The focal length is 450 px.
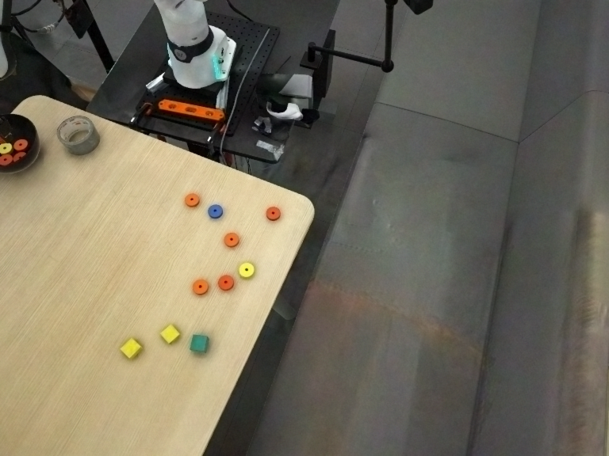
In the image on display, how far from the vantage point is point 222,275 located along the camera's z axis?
1.074 m

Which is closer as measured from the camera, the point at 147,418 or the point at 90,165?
the point at 147,418

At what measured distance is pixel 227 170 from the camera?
120.4 cm

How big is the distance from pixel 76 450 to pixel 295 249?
0.624 m

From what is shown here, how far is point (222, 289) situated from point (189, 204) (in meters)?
0.245

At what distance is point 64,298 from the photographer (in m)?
1.036

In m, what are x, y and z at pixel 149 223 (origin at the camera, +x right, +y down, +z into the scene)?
(-0.390, -0.011, 1.127)

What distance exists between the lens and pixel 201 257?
1.092 meters

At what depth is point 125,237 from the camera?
1.108 m

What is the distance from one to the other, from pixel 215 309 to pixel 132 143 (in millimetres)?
537

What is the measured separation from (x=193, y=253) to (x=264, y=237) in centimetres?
17.7

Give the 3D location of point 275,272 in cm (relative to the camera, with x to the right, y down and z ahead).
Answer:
(-7.0, 10.8, 108.1)

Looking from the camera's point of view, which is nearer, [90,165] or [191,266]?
[191,266]

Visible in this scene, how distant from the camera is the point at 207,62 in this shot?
1.244m

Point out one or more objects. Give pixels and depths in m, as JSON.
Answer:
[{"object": "grey tape roll", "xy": [69, 126], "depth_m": 1.209}, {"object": "spirit level", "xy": [212, 115], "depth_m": 1.289}, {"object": "black bowl", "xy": [16, 120], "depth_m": 1.197}]

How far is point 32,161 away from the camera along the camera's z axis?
117.0cm

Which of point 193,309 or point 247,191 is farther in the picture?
point 247,191

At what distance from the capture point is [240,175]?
3.932 feet
